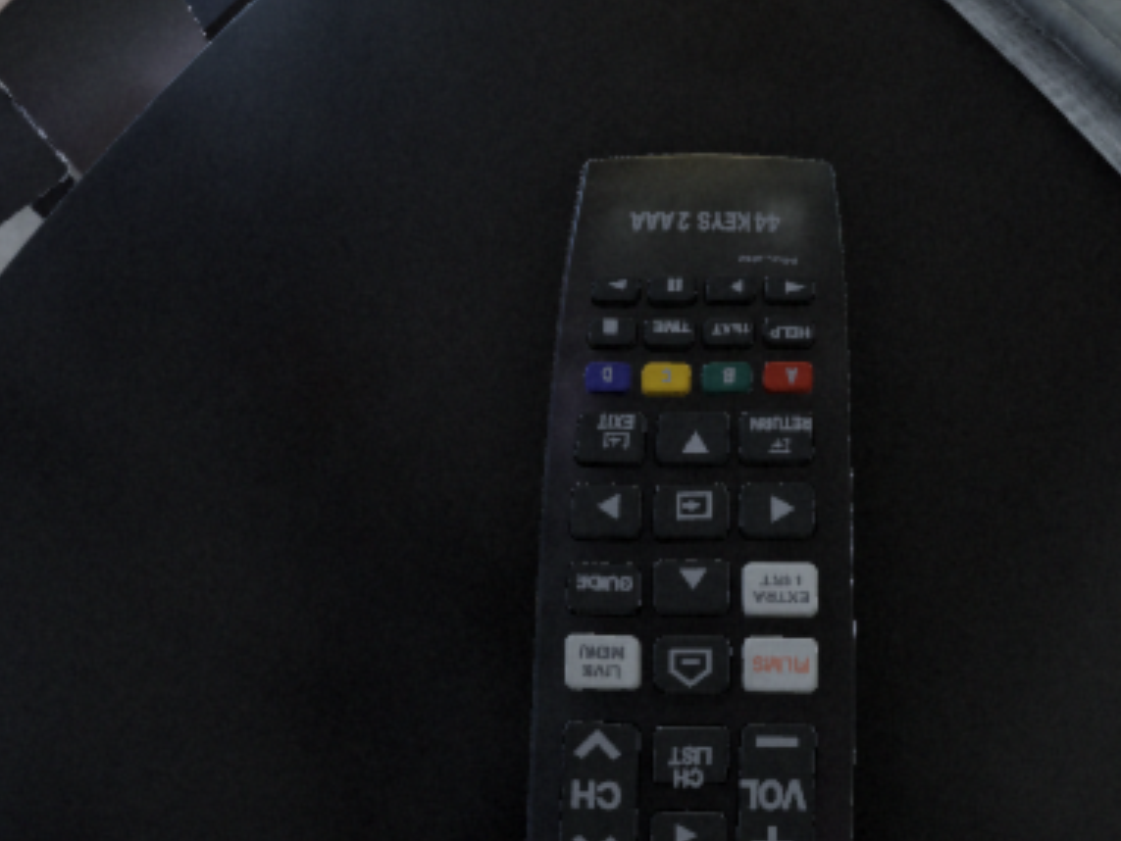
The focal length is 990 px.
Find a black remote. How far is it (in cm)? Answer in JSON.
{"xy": [675, 616], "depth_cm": 13.0}
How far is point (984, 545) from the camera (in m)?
0.165
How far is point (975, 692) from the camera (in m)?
0.155
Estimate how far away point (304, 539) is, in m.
0.167
